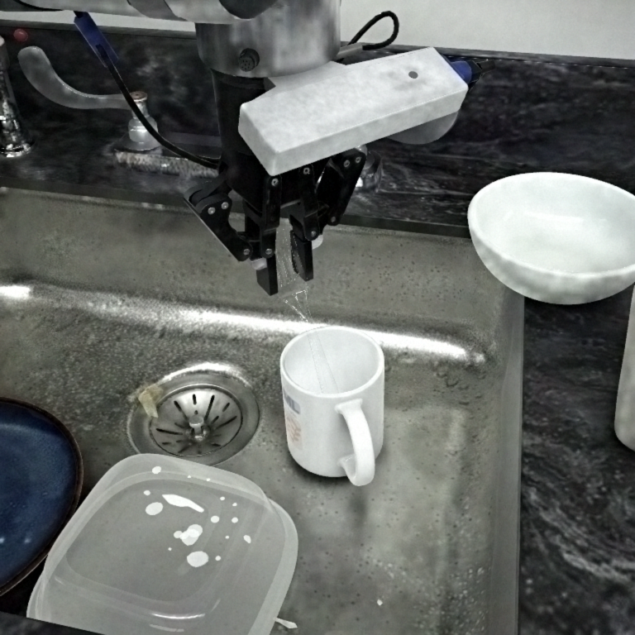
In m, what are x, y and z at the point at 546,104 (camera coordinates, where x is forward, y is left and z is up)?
(0.672, -0.206, 0.192)

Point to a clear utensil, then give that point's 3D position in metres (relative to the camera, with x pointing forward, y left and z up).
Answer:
(289,291), at (0.576, 0.021, 0.020)

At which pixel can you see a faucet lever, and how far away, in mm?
(45, 70), 673 mm

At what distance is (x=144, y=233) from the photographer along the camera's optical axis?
2.330 ft

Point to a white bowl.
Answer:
(520, 225)

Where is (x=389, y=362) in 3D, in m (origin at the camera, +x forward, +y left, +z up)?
(0.703, -0.067, -0.042)

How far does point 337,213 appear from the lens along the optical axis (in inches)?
21.87

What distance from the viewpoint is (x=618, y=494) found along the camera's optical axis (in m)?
0.42

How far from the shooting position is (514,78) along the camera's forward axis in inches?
26.10

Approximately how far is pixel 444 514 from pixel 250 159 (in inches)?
12.04

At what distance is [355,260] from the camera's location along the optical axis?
68.0 cm

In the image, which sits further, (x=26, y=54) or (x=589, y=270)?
(x=26, y=54)

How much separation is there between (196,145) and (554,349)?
1.266ft

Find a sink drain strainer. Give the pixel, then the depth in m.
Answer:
[218, 422], 0.688 m

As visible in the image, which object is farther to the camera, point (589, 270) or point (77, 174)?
point (77, 174)

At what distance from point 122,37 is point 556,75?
40.5 centimetres

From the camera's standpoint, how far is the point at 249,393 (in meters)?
0.69

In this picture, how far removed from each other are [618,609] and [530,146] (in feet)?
1.49

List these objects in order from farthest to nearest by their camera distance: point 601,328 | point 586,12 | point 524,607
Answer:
point 586,12, point 601,328, point 524,607

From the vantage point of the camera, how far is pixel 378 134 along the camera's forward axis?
420mm

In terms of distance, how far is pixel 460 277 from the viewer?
2.182 ft
